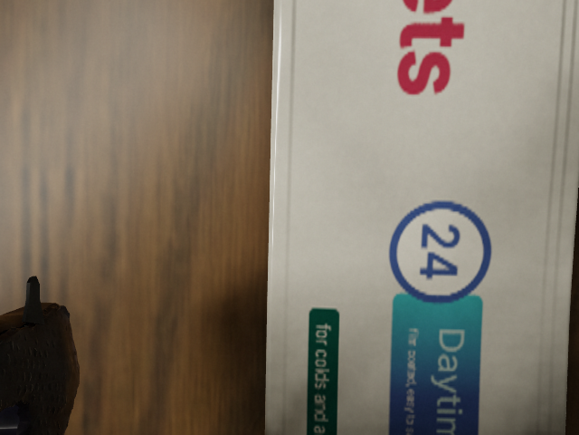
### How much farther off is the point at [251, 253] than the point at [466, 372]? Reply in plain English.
Depth difference is 2.9 centimeters.

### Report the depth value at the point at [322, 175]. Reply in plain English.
Around 8.2 centimeters.

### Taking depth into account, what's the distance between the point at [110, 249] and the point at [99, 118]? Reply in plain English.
Roughly 2.8 centimeters.

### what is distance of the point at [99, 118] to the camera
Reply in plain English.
Estimated at 11.1 centimeters.

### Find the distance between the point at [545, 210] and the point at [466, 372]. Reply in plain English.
Close to 2.9 centimeters.

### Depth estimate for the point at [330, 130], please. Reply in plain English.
That's 8.2 centimeters.

